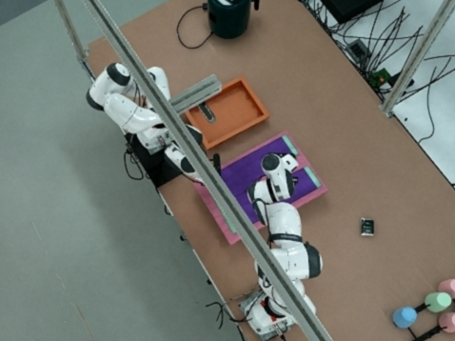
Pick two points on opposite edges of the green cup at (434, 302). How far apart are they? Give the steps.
Physical size ≈ 11.3 cm
Opposite edges: (424, 302), (450, 302)
Size in the image = 450 - 424 = 26 px
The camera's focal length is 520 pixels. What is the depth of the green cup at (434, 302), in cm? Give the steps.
Depth = focal length × physical size / size in the image = 520 × 11.3 / 26 = 226.0 cm
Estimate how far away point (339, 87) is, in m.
2.660
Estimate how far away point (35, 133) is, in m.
3.613
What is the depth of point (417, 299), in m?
2.293
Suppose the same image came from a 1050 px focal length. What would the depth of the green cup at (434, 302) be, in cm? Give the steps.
Depth = focal length × physical size / size in the image = 1050 × 11.3 / 26 = 456.3 cm
